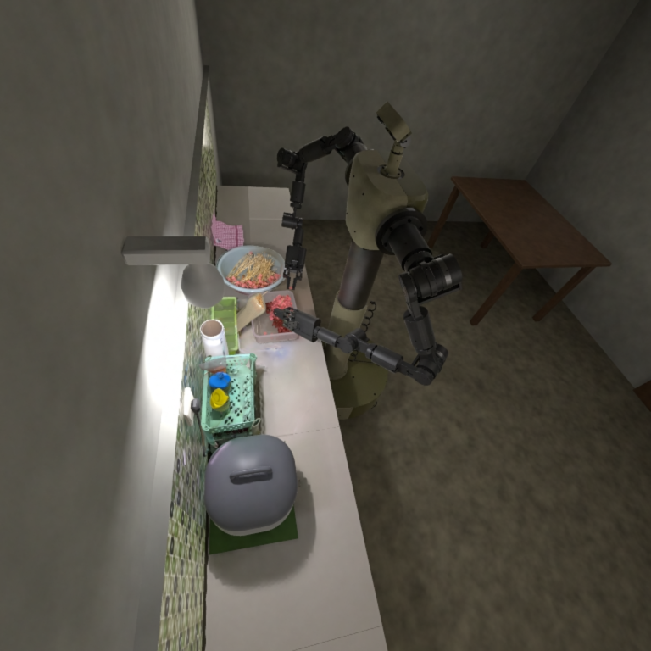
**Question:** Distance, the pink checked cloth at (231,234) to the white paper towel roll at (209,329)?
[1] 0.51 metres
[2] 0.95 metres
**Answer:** 2

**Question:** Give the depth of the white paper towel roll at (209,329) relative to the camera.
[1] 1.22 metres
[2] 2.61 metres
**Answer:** 1

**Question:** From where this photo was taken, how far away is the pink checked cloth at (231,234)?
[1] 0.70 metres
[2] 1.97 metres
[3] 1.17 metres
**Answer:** 2

